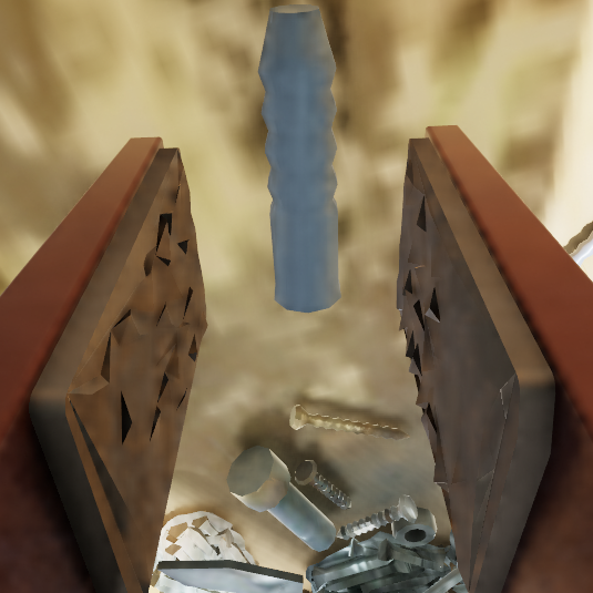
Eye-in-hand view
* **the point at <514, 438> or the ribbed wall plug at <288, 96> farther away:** ribbed wall plug at <288, 96>
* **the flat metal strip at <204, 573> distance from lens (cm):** 13.4
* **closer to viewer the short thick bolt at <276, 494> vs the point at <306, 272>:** point at <306, 272>
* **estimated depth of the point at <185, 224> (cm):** 6.3
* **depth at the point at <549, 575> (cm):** 3.3
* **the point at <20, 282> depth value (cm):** 4.1
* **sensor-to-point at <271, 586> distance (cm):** 13.8
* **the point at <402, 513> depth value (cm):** 12.5
